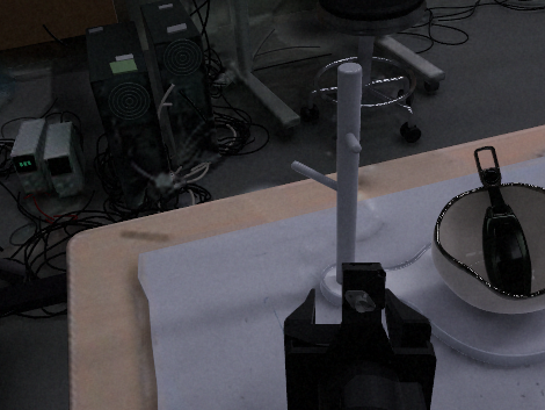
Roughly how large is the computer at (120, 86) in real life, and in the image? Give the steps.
Physical size ≈ 54.7 cm
Endpoints: (106, 24), (144, 189)
Apparent size = √((144 - 106)² + (189 - 24)²) = 169 px
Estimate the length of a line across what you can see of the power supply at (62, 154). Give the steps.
Physical size ≈ 26.8 cm
Endpoints: (52, 124), (76, 196)
Apparent size = √((76 - 52)² + (196 - 124)²) = 76 px
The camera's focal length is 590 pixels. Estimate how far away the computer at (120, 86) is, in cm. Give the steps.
Distance = focal length · physical size / apparent size = 590 · 54.7 / 169 = 191.0 cm
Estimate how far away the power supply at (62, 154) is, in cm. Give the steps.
Distance = focal length · physical size / apparent size = 590 · 26.8 / 76 = 208.1 cm
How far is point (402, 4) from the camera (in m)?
1.70
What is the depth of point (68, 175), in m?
1.96
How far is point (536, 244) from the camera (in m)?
0.60
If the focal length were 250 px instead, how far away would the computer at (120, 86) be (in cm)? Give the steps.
Distance = focal length · physical size / apparent size = 250 · 54.7 / 169 = 80.9 cm
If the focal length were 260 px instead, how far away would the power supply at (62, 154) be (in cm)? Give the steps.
Distance = focal length · physical size / apparent size = 260 · 26.8 / 76 = 91.7 cm
